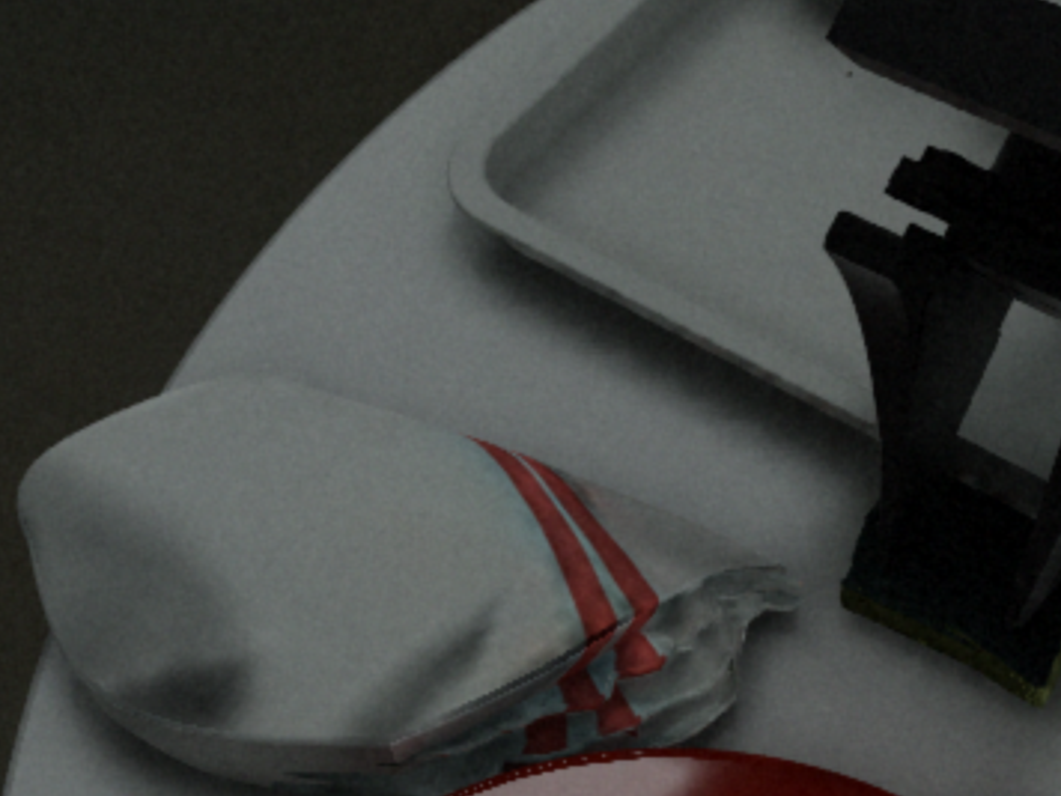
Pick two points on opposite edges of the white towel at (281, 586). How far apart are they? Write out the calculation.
Actual span: about 21.8 cm
Edge pixels: (18, 505), (714, 720)
Span in the image = sqrt((714 - 18)^2 + (720 - 505)^2) = 728 px
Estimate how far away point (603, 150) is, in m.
0.730
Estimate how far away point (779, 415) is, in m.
0.656
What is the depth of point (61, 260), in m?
1.767
